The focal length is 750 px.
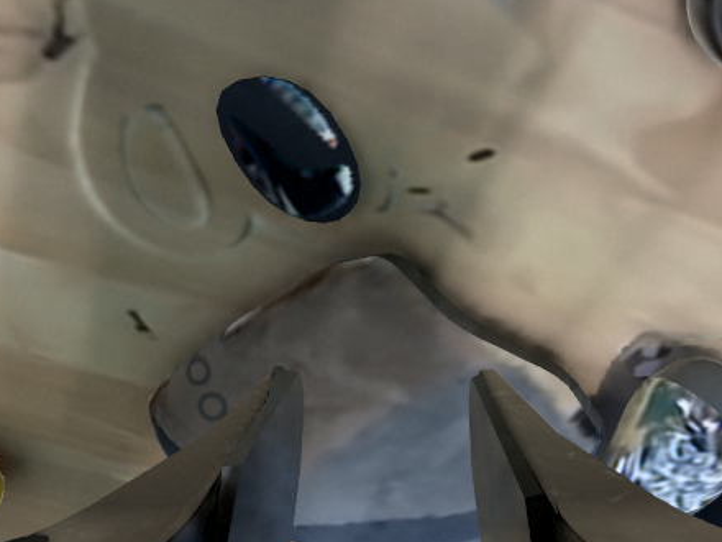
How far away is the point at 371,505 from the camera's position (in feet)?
0.72

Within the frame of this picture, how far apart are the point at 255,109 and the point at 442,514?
0.13 m

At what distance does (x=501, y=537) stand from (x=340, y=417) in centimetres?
10.7

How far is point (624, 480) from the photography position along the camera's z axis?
8.7 centimetres

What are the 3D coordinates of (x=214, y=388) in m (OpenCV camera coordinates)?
(-0.042, 0.034, 0.218)

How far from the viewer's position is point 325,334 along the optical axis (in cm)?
20.1

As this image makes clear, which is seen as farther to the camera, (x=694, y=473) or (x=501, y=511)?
(x=694, y=473)

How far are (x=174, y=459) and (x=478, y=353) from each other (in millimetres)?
117

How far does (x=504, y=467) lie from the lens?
10.0 centimetres

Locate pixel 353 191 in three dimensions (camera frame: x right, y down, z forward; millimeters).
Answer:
(-2, -20, 190)

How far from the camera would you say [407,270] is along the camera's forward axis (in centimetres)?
19.3

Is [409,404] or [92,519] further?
[409,404]

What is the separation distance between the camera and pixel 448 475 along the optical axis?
0.717 ft

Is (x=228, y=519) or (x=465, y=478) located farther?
(x=465, y=478)

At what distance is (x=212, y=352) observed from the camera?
21.5 cm

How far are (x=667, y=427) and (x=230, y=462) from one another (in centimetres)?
15.0

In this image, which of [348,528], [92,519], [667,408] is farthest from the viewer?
[348,528]

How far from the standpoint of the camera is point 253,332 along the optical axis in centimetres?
20.8

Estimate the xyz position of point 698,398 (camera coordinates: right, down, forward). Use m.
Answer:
(0.091, 0.034, 0.197)

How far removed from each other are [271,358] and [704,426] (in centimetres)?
12.0

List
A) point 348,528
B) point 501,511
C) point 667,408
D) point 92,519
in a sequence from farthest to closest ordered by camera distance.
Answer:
point 348,528
point 667,408
point 501,511
point 92,519

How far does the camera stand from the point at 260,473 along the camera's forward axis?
10.5cm

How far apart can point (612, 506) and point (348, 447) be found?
0.14 meters
